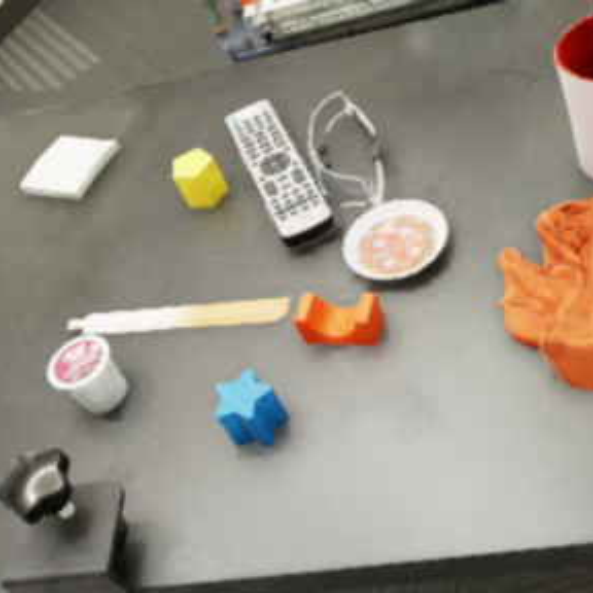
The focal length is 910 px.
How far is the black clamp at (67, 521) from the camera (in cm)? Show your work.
True size: about 7.1 cm
Edges: (16, 524), (125, 519)
Apparent size = sqrt((125 - 16)^2 + (524 - 519)^2) = 109 px
Distance from the camera = focal length * true size / apparent size = 910 * 7.1 / 109 = 59.3 cm
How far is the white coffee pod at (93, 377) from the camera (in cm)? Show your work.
True size: about 6.3 cm
Edges: (62, 346), (119, 403)
Apparent size = sqrt((119 - 62)^2 + (403 - 346)^2) = 81 px
Distance from the camera = focal length * true size / apparent size = 910 * 6.3 / 81 = 70.8 cm
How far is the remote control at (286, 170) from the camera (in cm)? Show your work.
True size: about 4.9 cm
Edges: (255, 186), (304, 162)
Apparent size = sqrt((304 - 255)^2 + (186 - 162)^2) = 55 px
Distance from the camera = focal length * true size / apparent size = 910 * 4.9 / 55 = 81.1 cm
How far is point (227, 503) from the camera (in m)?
0.634
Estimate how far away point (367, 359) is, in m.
0.684
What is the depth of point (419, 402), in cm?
64.6
